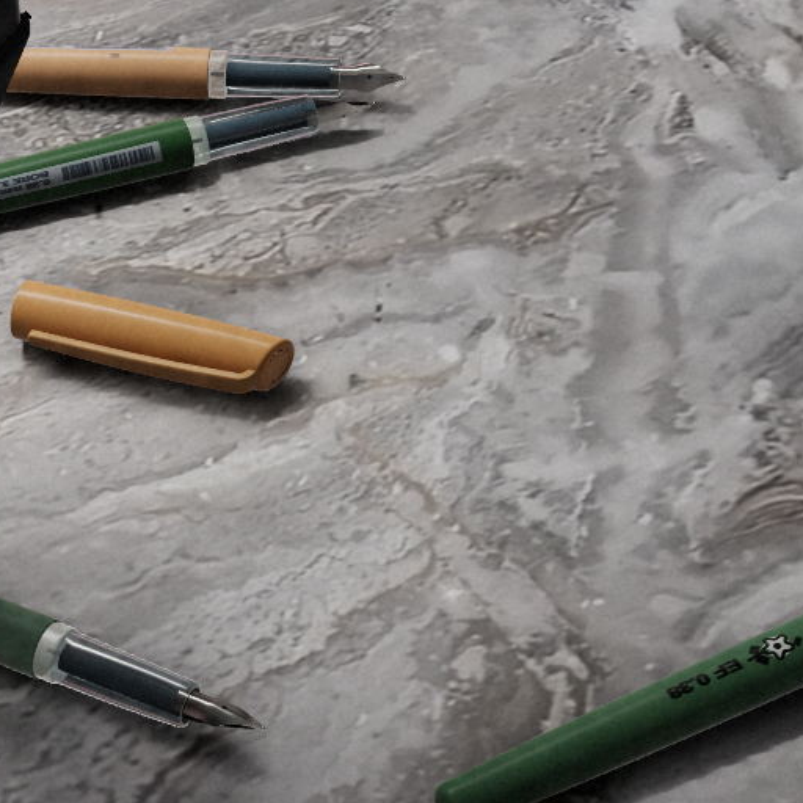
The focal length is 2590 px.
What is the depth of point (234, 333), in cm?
53.0
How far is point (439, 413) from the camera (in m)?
0.53
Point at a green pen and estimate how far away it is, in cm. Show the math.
Location: (527, 766)
Opposite edges: (624, 694), (650, 753)
Span in pixels = sqrt((650 - 624)^2 + (753 - 694)^2) = 64 px
True span ≈ 1.1 cm
Distance = focal length * true span / span in pixels = 2590 * 1.1 / 64 = 44.5 cm
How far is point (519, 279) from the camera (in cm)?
55.5
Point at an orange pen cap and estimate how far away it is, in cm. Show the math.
Location: (79, 325)
Opposite edges: (12, 308), (286, 371)
Span in pixels = sqrt((286 - 12)^2 + (371 - 308)^2) = 281 px
True span ≈ 5.9 cm
Distance = focal length * true span / span in pixels = 2590 * 5.9 / 281 = 54.4 cm
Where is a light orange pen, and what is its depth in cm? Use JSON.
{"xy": [281, 77], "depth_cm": 59.6}
